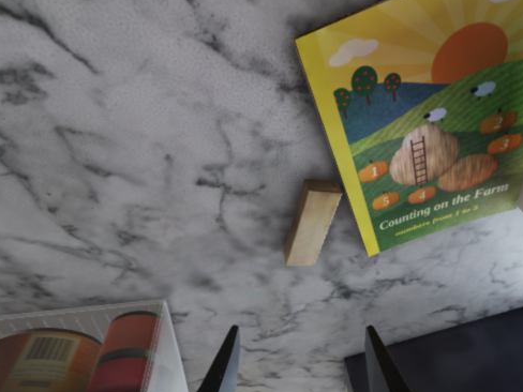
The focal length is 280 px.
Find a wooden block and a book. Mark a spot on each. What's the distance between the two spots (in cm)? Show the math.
Wooden block: pixel (300, 250), depth ≈ 21.5 cm
Book: pixel (402, 117), depth ≈ 17.1 cm
Offset in the image plane ≈ 11.2 cm
Depth offset = 21.5 − 17.1 = 4.4 cm
Distance = √(offset in the image plane² + depth offset²) = √(11.2² + 4.4²) = 12.0 cm
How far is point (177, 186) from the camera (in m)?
0.179
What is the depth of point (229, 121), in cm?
16.2
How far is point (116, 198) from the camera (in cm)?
17.5
